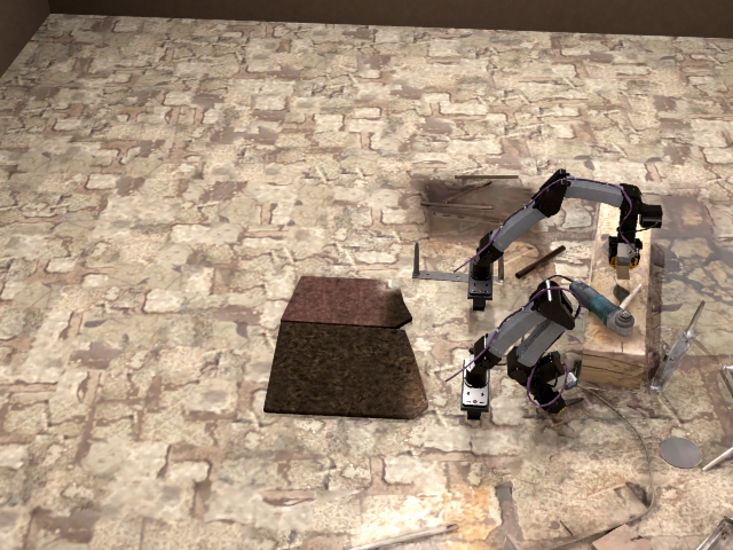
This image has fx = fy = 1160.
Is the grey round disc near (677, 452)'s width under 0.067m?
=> no
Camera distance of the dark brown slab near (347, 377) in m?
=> About 3.6m from the camera.
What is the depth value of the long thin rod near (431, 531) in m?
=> I'd say 3.1m.
